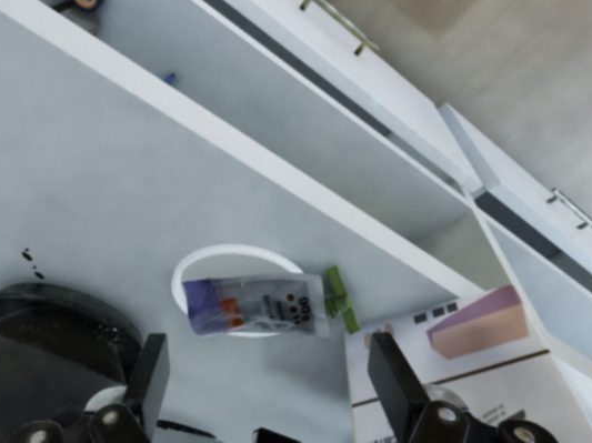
tool tip to the food sachet	129 millimeters
tool tip to the point at (322, 411)	351 millimeters
tool tip to the point at (210, 210)	110 millimeters
tool tip to the point at (7, 352)	228 millimeters
